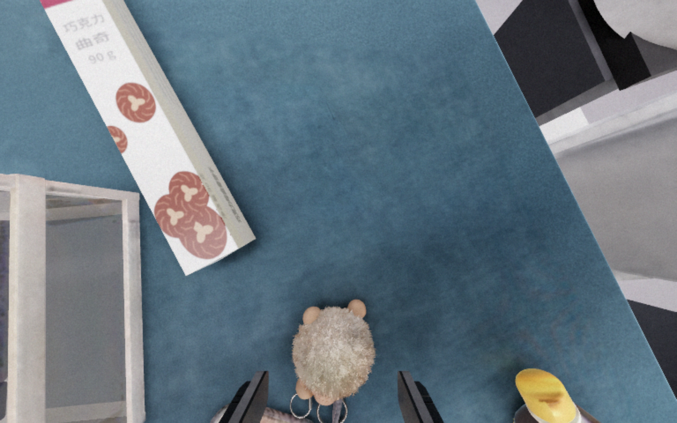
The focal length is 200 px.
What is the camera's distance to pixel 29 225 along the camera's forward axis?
0.123 m

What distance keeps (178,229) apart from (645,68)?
1.444 ft

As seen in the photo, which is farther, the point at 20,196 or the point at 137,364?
the point at 137,364

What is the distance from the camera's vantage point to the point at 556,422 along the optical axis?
0.480 feet

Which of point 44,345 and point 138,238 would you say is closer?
point 44,345

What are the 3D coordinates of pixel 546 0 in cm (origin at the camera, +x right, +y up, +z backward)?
(24.0, 24.5, -22.9)

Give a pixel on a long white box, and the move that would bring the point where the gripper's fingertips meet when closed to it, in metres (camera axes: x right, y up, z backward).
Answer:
(130, 80), offset (-0.162, 0.218, -0.021)

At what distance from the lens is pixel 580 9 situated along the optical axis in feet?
0.696

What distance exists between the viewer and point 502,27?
28.1cm

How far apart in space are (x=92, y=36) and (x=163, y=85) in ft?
0.155

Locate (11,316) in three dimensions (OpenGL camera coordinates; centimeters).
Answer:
(-19.1, -6.2, -11.5)

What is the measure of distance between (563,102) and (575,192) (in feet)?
0.503

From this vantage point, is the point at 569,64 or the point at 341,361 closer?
the point at 341,361

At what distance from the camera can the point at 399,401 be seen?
0.126 m

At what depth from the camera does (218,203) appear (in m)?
0.160

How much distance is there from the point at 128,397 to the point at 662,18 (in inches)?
22.70

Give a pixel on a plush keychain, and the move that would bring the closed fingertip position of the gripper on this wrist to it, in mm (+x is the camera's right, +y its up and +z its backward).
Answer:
[323,346], offset (-7, 16, -8)

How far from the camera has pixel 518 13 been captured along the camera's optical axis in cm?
25.7

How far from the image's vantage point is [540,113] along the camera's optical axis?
273 millimetres
